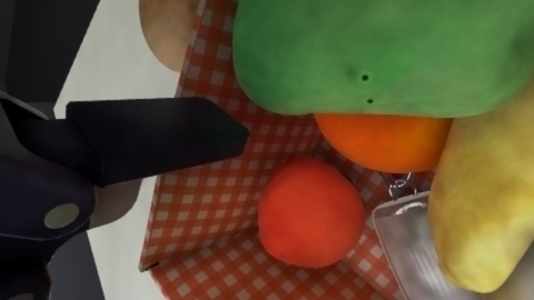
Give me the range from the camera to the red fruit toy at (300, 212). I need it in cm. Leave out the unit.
13.8
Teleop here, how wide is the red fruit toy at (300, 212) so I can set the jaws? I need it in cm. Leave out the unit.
4.8
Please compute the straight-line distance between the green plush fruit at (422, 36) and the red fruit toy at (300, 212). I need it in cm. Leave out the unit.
9.0
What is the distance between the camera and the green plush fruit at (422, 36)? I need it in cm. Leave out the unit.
6.6
